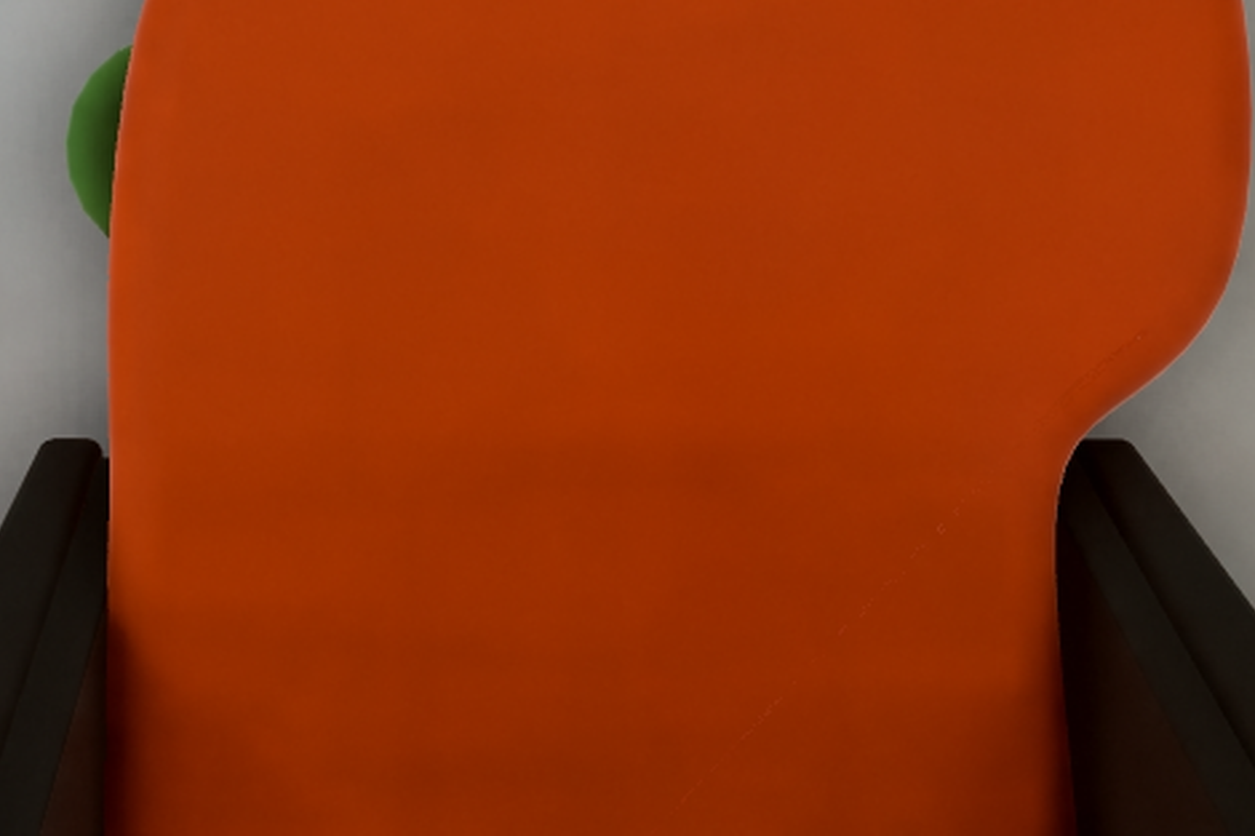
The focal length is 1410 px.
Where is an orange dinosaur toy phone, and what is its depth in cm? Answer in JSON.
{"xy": [874, 84], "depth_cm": 8.2}
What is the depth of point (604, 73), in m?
0.08
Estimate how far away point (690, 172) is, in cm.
8.2
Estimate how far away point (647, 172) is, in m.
0.08
